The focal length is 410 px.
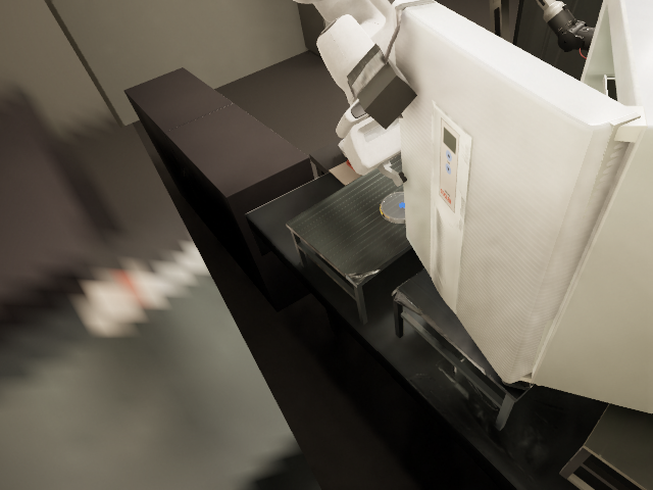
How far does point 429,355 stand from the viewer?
853 millimetres

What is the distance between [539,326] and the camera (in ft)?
1.613

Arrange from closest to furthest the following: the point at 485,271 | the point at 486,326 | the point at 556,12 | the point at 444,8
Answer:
1. the point at 444,8
2. the point at 485,271
3. the point at 486,326
4. the point at 556,12

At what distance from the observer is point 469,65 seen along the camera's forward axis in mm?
395

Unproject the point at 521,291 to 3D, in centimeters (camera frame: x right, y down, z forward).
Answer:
(21.7, 5.2, 46.0)

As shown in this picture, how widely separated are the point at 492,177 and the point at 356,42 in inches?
14.91

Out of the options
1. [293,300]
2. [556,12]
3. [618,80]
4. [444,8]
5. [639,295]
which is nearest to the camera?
[618,80]

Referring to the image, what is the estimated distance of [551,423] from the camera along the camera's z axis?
73.2 centimetres

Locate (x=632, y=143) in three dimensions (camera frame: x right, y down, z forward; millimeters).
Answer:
(221, -74, 300)

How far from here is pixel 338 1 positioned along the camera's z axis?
0.947 metres

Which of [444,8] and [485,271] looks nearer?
[444,8]

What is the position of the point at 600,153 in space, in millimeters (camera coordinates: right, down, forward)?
(202, -67, 306)

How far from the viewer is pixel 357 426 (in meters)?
1.494

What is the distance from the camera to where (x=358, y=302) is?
869 mm

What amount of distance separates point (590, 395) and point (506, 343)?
0.145m

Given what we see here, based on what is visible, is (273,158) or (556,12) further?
(273,158)

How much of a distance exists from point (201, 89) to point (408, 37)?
1.699 m

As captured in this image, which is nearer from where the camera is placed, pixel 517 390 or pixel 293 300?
pixel 517 390

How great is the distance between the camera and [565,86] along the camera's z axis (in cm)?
32.9

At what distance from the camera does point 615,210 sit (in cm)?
34.1

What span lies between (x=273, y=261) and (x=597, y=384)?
4.179 ft

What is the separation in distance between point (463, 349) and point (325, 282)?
16.45 inches

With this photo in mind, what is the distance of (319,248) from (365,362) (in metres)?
0.906
